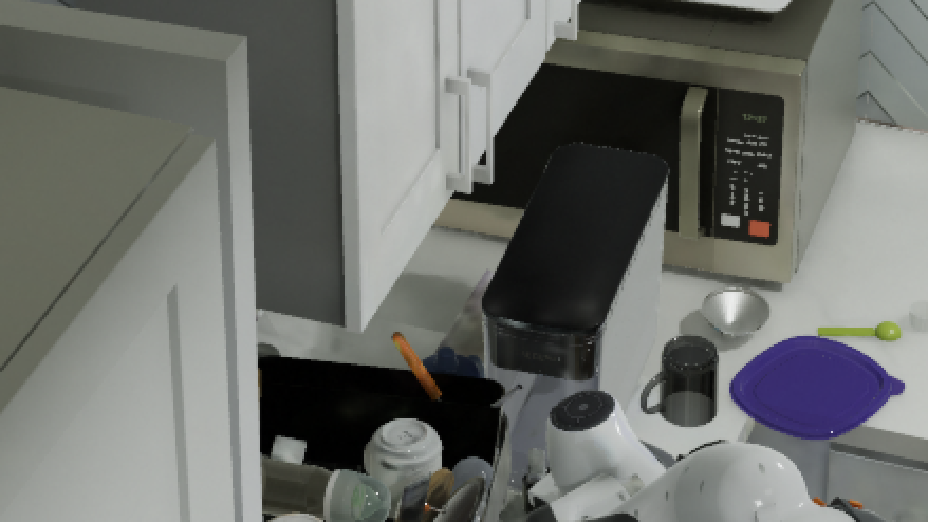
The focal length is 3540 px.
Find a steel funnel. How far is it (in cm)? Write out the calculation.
Pixel: (732, 318)
Edges: (701, 312), (768, 312)
Apparent span = 768 - 701 = 67 px
Actual span ≈ 8.6 cm
Depth = focal length · actual span / apparent span = 3540 · 8.6 / 67 = 454.4 cm
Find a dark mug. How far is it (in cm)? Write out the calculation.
Pixel: (688, 379)
Edges: (679, 336), (679, 426)
Apparent span = 426 - 336 = 90 px
Actual span ≈ 10.8 cm
Depth = focal length · actual span / apparent span = 3540 · 10.8 / 90 = 424.8 cm
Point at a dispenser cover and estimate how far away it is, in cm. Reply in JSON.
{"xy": [557, 248], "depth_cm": 411.4}
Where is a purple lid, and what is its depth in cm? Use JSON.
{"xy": [825, 389], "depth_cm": 430.2}
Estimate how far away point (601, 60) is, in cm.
439.0
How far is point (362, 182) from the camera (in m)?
3.695
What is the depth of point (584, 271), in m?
4.075
